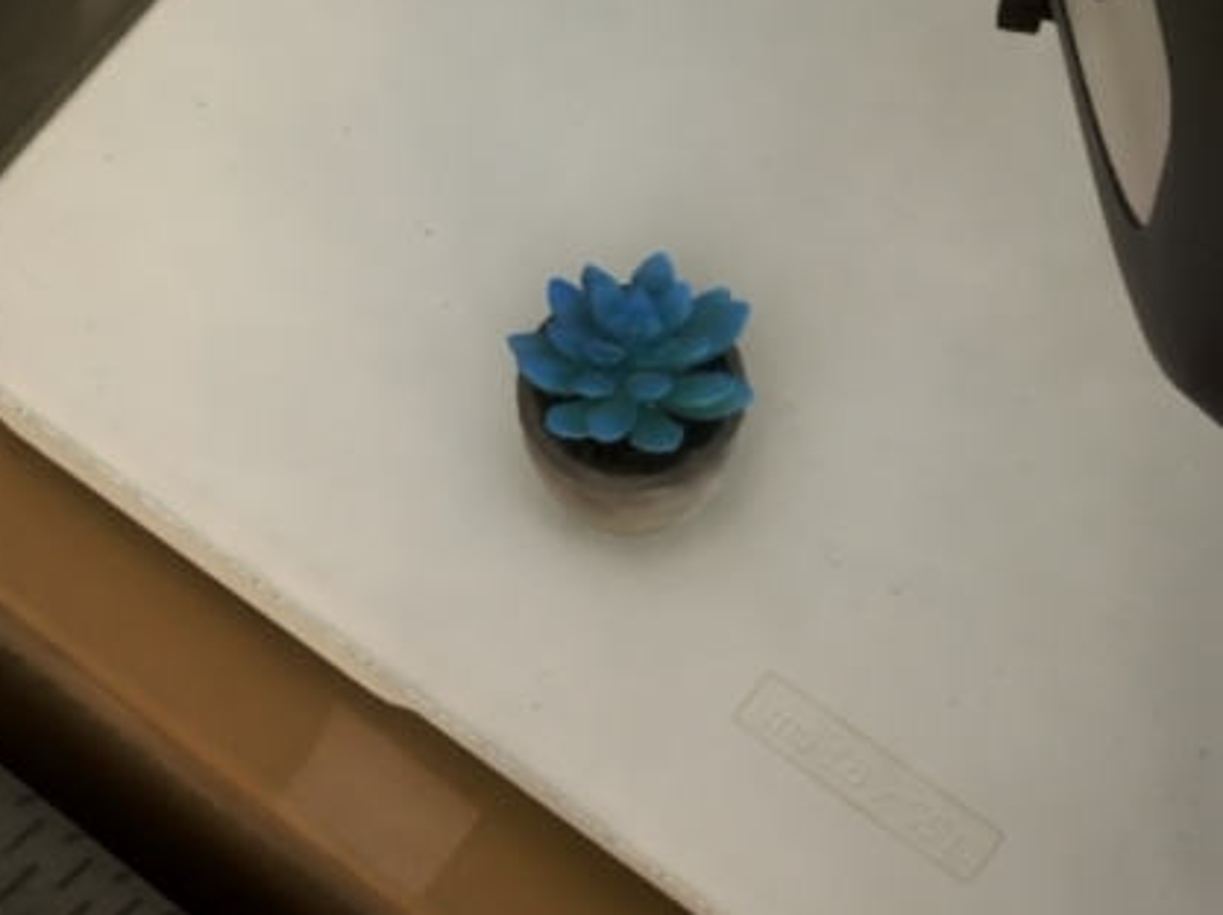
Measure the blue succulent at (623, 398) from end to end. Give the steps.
Physical span ≈ 6.1 cm
Edge pixels: (519, 414), (747, 380)
Span in the image = sqrt((747 - 519)^2 + (414 - 380)^2) = 231 px
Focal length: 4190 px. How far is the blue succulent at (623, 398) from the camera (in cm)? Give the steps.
Distance from the camera = focal length * physical span / span in the image = 4190 * 6.1 / 231 = 110.6 cm
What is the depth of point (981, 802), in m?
1.106
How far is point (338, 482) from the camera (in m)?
1.155
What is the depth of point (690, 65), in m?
1.200
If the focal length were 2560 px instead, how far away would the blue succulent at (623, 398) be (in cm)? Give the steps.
Distance from the camera = focal length * physical span / span in the image = 2560 * 6.1 / 231 = 67.6 cm
